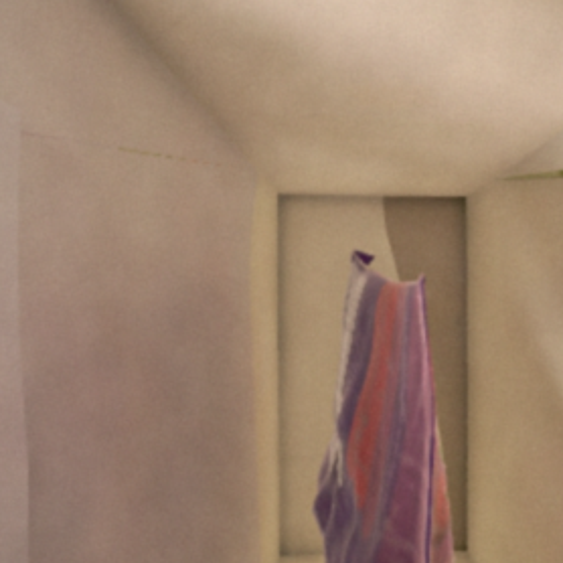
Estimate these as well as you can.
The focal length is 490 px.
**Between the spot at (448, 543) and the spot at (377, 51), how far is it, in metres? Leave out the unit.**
0.096

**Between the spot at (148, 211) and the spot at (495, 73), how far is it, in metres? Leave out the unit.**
0.086

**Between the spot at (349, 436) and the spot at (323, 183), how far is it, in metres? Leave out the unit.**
0.159

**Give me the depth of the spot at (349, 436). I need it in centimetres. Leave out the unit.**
12.1

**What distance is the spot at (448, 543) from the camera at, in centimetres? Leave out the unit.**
8.7

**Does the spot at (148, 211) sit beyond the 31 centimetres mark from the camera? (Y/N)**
N

